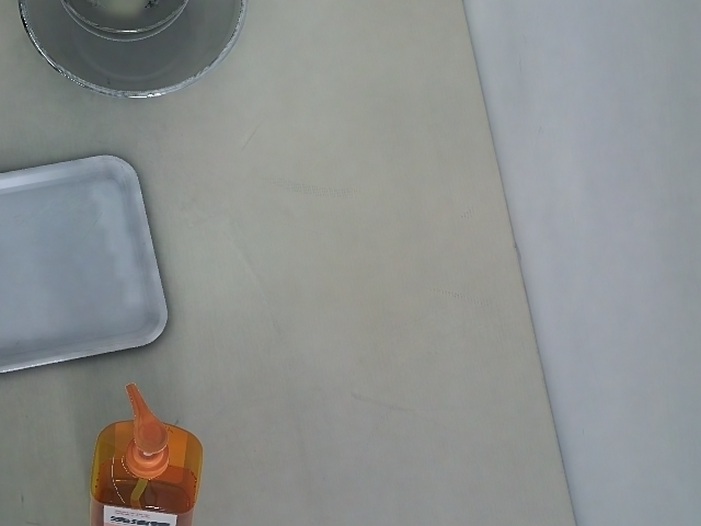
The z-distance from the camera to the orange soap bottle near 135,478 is 2.0m.
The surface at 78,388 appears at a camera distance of 2.2m.
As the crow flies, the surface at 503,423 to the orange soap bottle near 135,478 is 0.4m.
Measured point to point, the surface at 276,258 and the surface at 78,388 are 0.2m apart.
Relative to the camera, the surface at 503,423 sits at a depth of 2.3m.
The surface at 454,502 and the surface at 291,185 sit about 0.3m from each other.
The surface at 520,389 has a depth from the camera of 2.3m.
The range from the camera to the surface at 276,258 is 2.3m.
